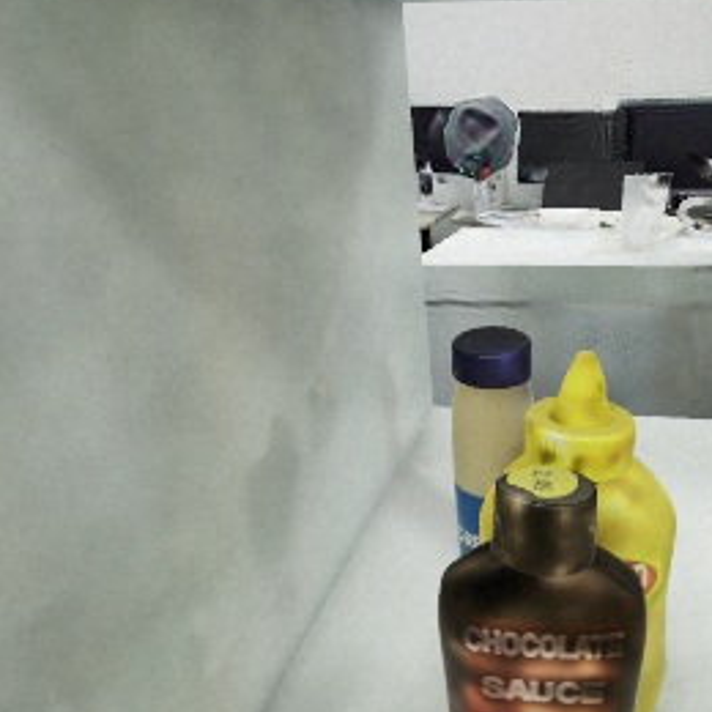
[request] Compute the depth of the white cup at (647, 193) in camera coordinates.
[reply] Close to 63.1 centimetres.
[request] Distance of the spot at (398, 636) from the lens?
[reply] The camera is 30.4 centimetres from the spot at (398, 636).
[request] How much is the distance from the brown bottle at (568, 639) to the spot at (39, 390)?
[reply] Straight line: 16.4 centimetres.
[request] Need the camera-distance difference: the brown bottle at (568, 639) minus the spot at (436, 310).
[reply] Depth difference is -56.2 centimetres.
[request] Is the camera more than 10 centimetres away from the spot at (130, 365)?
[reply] yep
